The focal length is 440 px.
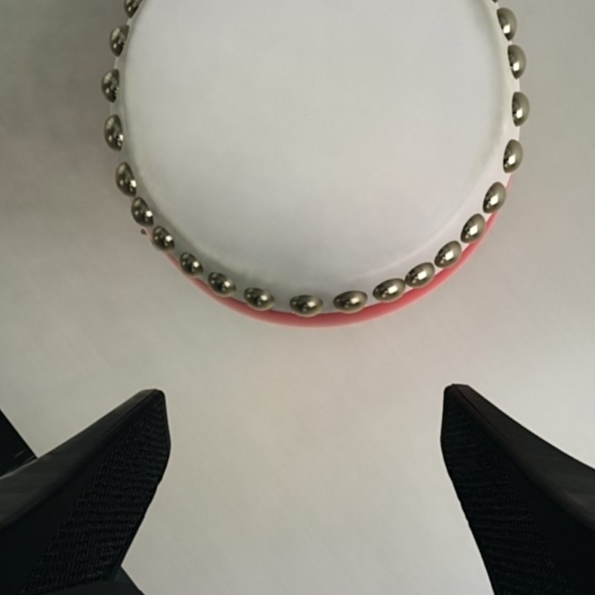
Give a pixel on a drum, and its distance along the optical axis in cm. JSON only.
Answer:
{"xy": [371, 160], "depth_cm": 11.7}

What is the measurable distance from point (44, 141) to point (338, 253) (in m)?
0.20

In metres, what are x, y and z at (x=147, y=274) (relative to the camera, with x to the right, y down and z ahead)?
(-0.077, -0.013, 0.233)

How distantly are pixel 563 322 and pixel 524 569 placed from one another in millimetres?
168

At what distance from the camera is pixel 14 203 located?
236 mm

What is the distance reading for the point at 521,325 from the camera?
0.22 metres

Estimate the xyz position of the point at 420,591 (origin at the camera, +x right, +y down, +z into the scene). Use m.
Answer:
(0.064, 0.152, 0.232)

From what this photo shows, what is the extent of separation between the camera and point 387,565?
233mm

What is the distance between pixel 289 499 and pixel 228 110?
0.19m

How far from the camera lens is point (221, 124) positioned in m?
0.12

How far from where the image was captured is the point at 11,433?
0.800 ft

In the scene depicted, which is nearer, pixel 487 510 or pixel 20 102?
pixel 487 510

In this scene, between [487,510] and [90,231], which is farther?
[90,231]

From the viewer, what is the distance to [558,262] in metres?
0.22

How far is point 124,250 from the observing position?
233 mm

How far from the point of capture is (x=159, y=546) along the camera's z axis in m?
0.24

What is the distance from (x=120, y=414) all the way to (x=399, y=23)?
123 millimetres

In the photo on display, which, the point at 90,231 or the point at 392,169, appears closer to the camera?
the point at 392,169
